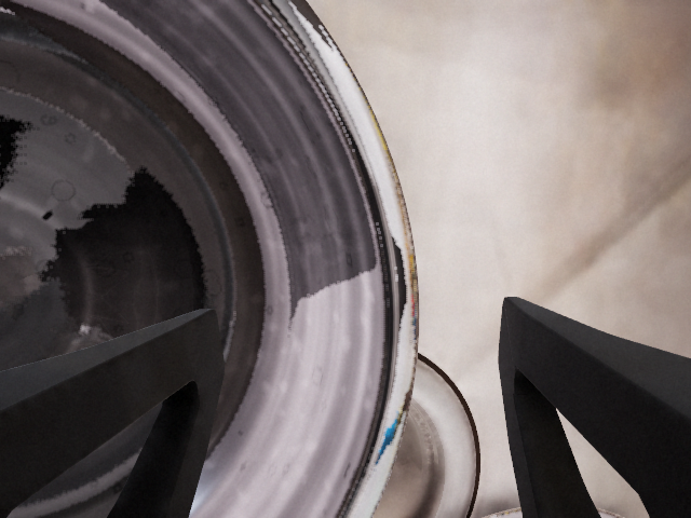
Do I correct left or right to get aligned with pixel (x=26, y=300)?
Left for pixel (x=26, y=300).

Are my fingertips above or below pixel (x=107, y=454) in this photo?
In the photo, the fingertips are above pixel (x=107, y=454).

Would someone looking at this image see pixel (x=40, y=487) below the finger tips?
Yes.

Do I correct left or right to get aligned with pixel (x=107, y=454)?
Left for pixel (x=107, y=454).

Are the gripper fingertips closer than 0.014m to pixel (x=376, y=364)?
no

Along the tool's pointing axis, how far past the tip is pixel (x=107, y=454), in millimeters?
37mm forward.

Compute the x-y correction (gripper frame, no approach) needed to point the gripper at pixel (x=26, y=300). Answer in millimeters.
It's 92mm left and 19mm down in the gripper's frame.

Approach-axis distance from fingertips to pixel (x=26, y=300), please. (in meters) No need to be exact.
Close to 0.05m.

